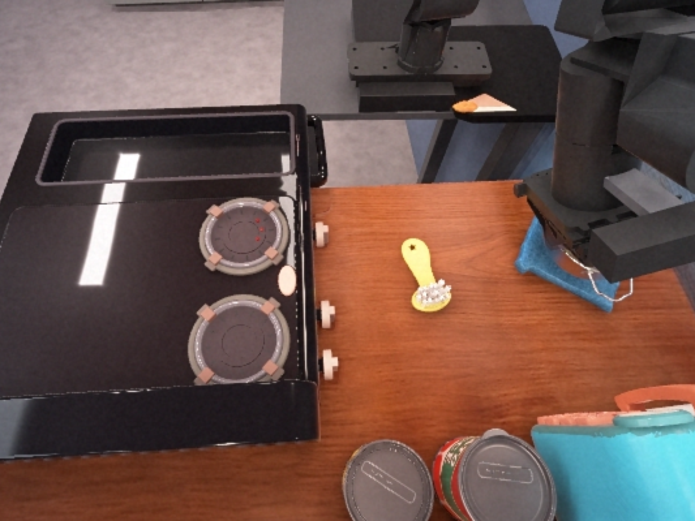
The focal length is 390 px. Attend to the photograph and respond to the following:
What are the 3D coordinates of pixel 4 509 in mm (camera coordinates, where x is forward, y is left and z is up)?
(317, 292, -213)

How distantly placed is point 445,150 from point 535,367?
813 millimetres

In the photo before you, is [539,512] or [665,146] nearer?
[665,146]

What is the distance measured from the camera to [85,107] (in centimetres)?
152.5

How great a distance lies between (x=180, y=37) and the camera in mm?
1742

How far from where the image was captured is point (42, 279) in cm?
35.3

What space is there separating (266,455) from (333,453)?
6.0cm

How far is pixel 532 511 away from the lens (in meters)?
0.275

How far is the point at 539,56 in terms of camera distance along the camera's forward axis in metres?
0.612

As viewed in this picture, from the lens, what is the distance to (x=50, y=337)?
0.329 metres

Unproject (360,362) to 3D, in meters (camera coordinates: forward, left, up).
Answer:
(0.389, -0.012, -0.103)

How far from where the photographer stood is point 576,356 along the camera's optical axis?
0.404 meters

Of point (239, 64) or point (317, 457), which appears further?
point (239, 64)

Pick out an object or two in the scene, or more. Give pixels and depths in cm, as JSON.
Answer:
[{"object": "tomato sauce can", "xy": [454, 490], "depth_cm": 28.9}, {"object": "stove burner", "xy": [241, 326], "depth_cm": 34.1}, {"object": "yellow brush", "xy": [428, 301], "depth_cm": 39.4}]

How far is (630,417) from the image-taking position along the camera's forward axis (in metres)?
0.243

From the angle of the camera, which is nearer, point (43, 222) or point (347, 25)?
point (43, 222)

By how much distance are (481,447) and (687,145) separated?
0.227m

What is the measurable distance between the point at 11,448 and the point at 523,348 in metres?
0.439
